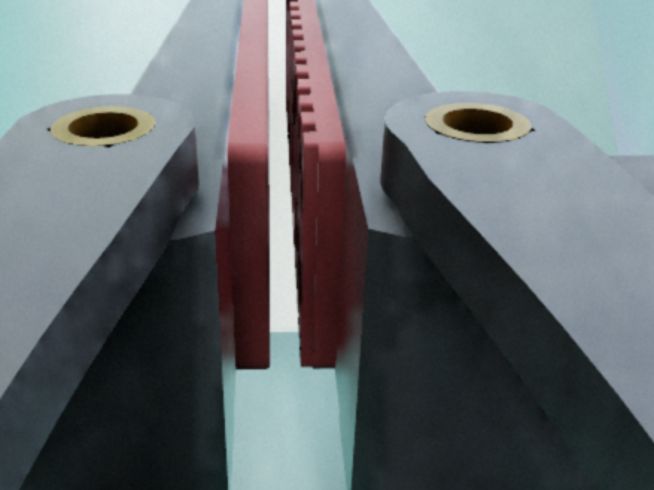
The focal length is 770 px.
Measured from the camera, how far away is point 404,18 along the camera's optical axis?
0.173m

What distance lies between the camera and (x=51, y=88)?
15.7 centimetres

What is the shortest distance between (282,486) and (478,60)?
0.099 meters

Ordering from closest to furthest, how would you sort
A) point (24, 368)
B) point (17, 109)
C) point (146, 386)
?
point (24, 368) → point (146, 386) → point (17, 109)

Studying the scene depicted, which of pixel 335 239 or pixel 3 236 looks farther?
pixel 335 239

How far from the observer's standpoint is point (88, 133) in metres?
0.046

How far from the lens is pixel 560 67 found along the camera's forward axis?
0.546 feet

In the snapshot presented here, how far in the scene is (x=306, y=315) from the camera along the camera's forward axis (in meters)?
0.065

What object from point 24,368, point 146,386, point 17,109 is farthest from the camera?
point 17,109

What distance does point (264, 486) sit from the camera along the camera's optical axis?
0.115 metres

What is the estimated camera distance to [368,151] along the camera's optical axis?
0.053 m

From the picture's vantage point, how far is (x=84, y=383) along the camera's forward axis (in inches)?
1.85

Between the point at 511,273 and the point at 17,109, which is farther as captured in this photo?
the point at 17,109

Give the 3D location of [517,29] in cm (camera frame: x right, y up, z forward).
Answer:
(4.2, 4.7, 17.2)

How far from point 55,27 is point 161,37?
2.4cm

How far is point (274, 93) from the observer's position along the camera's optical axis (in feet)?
0.412

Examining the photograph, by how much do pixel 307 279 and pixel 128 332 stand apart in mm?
21

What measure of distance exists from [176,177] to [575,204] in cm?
2.0

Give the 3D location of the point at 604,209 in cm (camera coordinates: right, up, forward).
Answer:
(1.3, 0.2, 3.7)

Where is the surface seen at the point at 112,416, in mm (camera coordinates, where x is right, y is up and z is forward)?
(-14, -11, 48)

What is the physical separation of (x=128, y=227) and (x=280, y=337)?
9.5cm

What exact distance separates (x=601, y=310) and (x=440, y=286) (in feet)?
0.052

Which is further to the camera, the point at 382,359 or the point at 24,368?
the point at 382,359
